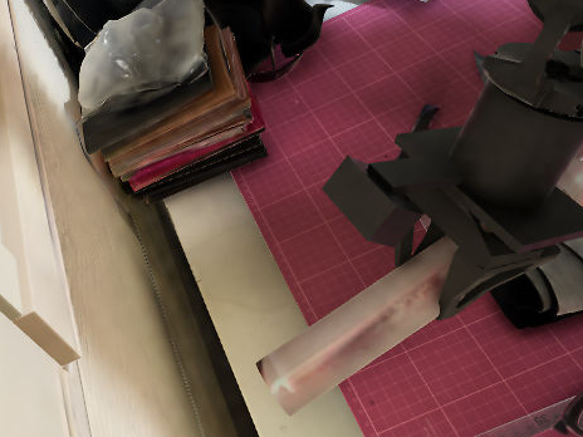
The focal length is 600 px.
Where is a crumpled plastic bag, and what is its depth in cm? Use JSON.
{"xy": [113, 75], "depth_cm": 56.2}
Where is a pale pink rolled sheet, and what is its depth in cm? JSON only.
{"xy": [338, 332], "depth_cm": 39.2}
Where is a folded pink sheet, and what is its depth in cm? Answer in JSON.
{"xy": [170, 157], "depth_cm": 60.8}
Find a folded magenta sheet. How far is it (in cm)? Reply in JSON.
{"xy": [217, 143], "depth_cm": 60.3}
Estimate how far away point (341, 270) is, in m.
0.536
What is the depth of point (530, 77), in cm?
27.2
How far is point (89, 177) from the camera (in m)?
0.560
